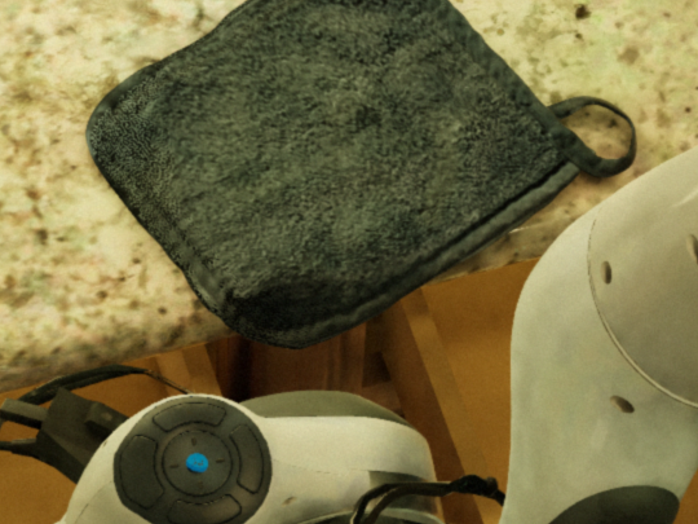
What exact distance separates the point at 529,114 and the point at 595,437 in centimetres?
49.8

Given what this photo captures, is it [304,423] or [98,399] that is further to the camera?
[98,399]

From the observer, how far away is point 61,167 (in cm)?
261.2

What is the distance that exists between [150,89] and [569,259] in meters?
0.521

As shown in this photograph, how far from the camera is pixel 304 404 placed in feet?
7.664

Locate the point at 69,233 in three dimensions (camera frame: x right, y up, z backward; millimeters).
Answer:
(-146, 15, -2591)

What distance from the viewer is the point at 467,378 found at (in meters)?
2.748

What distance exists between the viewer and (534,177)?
2609 mm

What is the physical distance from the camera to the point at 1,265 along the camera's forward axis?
8.462ft

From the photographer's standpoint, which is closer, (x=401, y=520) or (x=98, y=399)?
(x=401, y=520)

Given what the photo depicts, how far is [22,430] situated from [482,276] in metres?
0.274

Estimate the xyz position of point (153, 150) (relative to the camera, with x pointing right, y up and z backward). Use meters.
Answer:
(-0.103, 0.058, -2.612)

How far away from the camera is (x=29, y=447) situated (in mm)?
2447

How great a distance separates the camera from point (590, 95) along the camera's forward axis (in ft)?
8.682

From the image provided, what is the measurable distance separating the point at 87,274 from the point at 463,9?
0.261 meters

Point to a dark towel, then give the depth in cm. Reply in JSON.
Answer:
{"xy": [268, 139], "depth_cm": 261.6}

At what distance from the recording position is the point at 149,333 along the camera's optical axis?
8.417ft

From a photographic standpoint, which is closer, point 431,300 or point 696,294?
point 696,294
